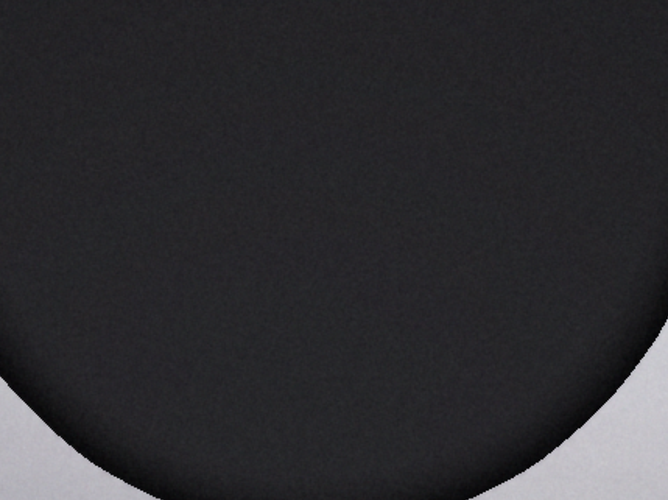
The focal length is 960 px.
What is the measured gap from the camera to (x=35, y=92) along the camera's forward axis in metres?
0.018

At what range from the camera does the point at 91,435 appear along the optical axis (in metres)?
0.019

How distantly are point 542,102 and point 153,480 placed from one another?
0.035ft

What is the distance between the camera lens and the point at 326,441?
0.019 m

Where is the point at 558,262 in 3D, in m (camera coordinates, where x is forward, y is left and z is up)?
(0.019, -0.004, 0.000)

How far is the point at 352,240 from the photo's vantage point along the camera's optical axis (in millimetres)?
18

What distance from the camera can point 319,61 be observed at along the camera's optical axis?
0.018 meters

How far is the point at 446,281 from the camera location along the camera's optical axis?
1.9cm

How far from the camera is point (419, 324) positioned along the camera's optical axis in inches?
0.74

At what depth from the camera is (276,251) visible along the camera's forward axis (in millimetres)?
18

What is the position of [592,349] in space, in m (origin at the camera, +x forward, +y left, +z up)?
(0.019, -0.005, -0.002)

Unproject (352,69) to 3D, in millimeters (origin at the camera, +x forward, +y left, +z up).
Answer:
(18, 0, 3)

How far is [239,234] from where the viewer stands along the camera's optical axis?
1.8 cm
